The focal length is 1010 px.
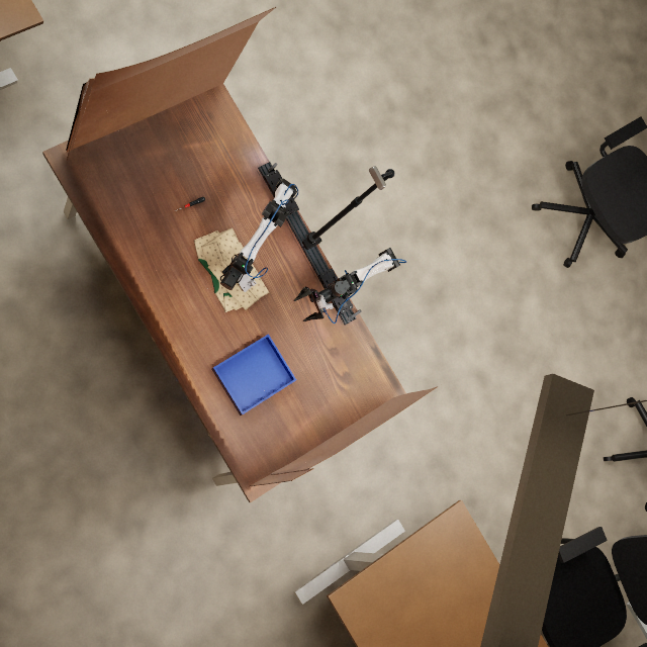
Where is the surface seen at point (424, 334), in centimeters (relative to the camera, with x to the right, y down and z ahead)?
(54.0, 5.7, 542.3)

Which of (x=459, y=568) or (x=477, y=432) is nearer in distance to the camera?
(x=459, y=568)

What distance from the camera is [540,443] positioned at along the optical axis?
2.708 meters

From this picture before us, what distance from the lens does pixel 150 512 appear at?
4781 millimetres

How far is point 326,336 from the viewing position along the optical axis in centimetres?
444.1

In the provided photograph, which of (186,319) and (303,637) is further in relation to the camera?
(303,637)

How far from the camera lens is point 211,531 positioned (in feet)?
15.942

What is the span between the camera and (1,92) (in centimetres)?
492.0

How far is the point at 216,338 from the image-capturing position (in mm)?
4277

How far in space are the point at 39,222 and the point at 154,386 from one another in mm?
960

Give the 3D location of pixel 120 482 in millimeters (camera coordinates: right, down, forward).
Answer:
(-955, 750, 4762)

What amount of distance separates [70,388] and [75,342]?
224 millimetres

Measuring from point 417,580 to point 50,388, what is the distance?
1.904 metres

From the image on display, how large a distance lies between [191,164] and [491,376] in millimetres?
2108

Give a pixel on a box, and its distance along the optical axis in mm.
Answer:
(261, 359), 4319 mm

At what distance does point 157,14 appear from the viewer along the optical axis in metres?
5.261

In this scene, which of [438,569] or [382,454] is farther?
[382,454]

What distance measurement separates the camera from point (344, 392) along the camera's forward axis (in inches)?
173.99
